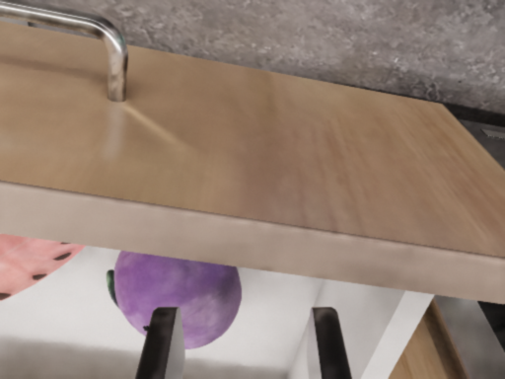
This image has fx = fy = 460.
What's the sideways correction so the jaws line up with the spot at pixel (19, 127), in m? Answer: 0.08 to the left
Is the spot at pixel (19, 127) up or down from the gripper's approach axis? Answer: up
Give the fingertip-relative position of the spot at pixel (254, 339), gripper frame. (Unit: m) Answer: 0.00 to the right / 0.18 down / 0.15 forward
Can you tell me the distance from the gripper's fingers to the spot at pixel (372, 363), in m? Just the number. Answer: 0.12
